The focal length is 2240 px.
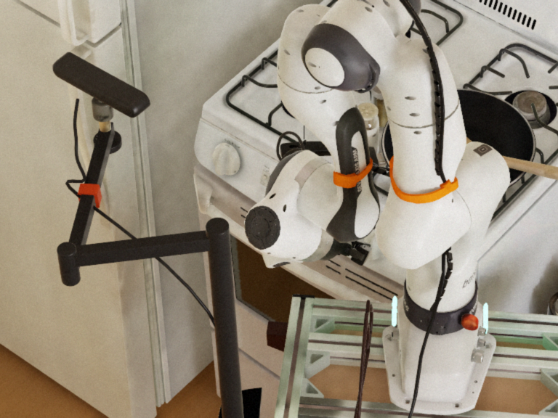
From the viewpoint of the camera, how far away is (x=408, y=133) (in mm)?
3315

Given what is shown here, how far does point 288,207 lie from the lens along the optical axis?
357.7 cm

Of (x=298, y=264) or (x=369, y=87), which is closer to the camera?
(x=369, y=87)

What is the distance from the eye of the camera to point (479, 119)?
3.997m

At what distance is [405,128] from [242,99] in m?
0.868

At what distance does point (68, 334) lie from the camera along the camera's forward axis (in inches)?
182.46

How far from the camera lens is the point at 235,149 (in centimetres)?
406.7

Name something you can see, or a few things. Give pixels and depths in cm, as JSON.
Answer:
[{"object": "stove grate", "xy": [245, 77], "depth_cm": 410.5}, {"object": "knob", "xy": [223, 164], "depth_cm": 407.0}]

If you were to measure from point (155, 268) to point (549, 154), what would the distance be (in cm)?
86.4

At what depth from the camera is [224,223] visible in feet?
10.550

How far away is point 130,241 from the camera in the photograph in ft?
10.568

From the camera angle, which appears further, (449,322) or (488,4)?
(488,4)

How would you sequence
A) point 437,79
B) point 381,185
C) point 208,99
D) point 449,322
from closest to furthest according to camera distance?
1. point 437,79
2. point 449,322
3. point 381,185
4. point 208,99

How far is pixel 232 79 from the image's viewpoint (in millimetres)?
4142

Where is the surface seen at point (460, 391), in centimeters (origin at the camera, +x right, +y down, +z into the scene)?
(29.2, 29.4, 360.1)

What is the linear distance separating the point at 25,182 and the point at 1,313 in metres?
0.531

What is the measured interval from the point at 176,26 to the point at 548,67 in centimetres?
69.7

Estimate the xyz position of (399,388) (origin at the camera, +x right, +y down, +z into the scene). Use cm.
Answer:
(19.5, 29.2, 363.1)
